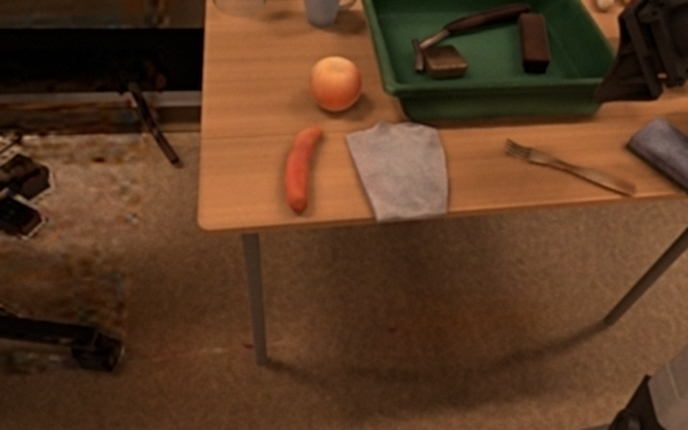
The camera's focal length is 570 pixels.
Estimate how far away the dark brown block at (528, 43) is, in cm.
81.4
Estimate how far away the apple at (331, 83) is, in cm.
72.8
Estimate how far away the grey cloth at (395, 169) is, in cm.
72.5
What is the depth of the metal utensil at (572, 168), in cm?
69.1
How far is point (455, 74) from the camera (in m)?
0.809
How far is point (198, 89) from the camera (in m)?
1.401
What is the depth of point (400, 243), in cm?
119.1
